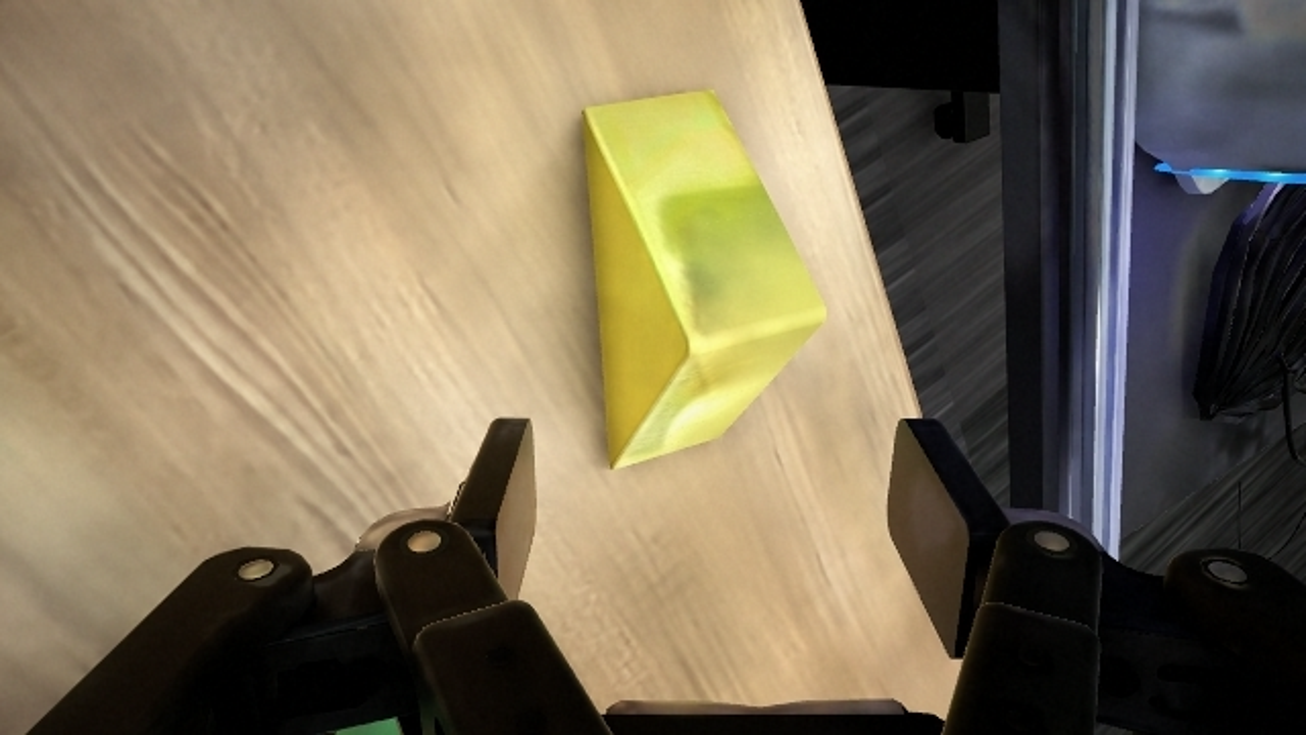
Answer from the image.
the yellow triangular block at (x=735, y=274) width (real): 5.6 centimeters
the yellow triangular block at (x=735, y=274) span: 9.7 centimeters
the yellow triangular block at (x=735, y=274) camera depth: 21.7 centimeters
